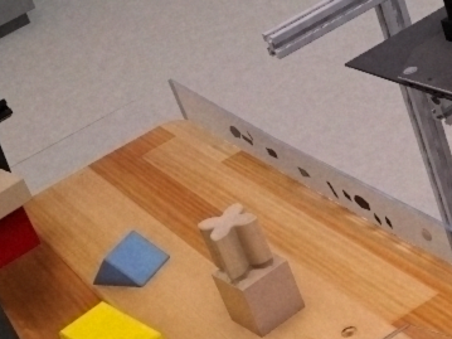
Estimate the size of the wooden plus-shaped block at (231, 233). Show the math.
Actual size: about 2.8 cm
Edges: (221, 215), (249, 265)
Size in pixels = sqrt((249 - 221)^2 + (265 - 215)^2) = 57 px
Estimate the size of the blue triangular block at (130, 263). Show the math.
Actual size: about 3.4 cm
Edges: (111, 285), (150, 243)
Size in pixels = sqrt((150 - 111)^2 + (285 - 243)^2) = 57 px
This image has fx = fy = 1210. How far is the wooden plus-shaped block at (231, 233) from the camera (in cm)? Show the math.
Depth = focal length * actual size / size in pixels = 1210 * 2.8 / 57 = 59.4 cm
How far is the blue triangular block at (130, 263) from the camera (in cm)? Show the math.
Depth = focal length * actual size / size in pixels = 1210 * 3.4 / 57 = 72.2 cm
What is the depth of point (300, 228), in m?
0.675
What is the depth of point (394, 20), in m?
1.025
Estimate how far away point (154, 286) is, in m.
0.678
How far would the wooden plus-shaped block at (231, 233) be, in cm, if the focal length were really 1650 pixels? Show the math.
Depth = focal length * actual size / size in pixels = 1650 * 2.8 / 57 = 81.1 cm
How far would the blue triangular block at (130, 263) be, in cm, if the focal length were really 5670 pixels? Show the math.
Depth = focal length * actual size / size in pixels = 5670 * 3.4 / 57 = 338.2 cm
